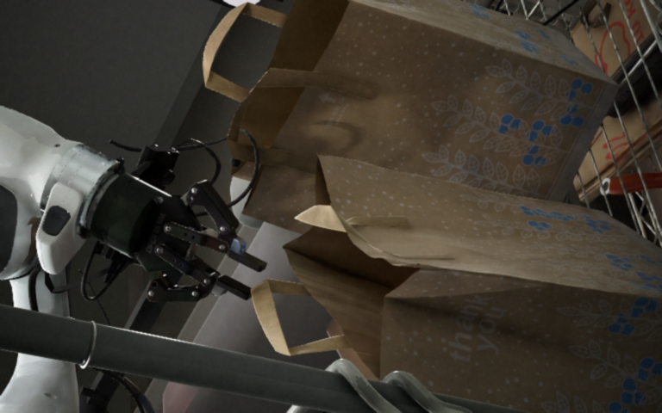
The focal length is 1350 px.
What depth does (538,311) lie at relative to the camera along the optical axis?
1.21 metres

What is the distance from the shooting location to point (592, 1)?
2.17 m

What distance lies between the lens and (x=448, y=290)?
118.2cm

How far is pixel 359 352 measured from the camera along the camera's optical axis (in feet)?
3.95

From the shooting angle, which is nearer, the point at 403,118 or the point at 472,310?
the point at 472,310

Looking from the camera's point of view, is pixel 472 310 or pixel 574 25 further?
pixel 574 25

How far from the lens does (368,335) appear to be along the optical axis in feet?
4.12

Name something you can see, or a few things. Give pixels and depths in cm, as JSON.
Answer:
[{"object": "grey metal stand", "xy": [132, 352], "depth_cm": 86.4}]

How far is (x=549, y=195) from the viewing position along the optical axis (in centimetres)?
159.1

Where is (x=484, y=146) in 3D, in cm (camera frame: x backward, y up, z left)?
(-154.6, 6.9, -17.5)

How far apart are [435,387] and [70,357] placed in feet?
1.37

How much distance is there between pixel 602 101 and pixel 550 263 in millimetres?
332

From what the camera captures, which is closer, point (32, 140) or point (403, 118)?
point (32, 140)

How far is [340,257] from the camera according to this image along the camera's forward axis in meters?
1.43

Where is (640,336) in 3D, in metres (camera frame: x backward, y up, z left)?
(-1.231, -0.119, -0.281)

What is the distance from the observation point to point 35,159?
53.62 inches

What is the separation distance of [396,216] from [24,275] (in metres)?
0.41

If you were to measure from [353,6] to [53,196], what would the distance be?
1.201ft
